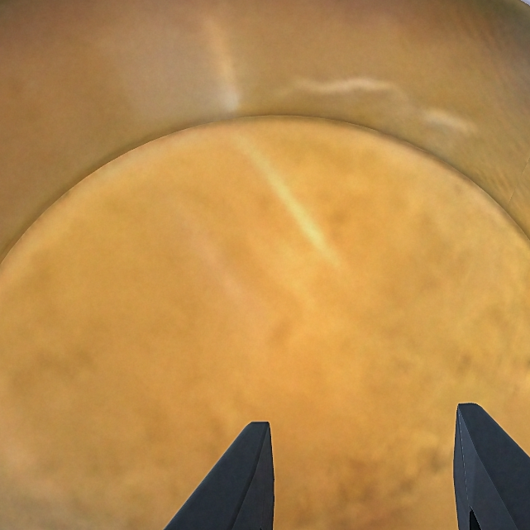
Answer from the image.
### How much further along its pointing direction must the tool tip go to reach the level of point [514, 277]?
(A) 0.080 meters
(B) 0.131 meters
B

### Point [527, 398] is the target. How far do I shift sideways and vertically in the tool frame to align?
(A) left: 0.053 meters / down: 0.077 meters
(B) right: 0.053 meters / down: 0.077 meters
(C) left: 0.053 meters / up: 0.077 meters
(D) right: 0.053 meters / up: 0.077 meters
B

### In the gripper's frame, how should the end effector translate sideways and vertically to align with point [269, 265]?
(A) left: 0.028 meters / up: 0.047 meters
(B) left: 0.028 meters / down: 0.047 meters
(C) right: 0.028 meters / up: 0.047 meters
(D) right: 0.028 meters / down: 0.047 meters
B

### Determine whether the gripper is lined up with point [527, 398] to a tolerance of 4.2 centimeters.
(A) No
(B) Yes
A

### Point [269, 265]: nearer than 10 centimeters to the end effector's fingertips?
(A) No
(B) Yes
A

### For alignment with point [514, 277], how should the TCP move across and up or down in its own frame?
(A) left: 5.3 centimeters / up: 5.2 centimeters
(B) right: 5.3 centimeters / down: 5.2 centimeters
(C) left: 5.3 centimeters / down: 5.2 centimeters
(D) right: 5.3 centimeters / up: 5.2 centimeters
B

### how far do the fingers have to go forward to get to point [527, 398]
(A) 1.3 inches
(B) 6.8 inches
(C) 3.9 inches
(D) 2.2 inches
C

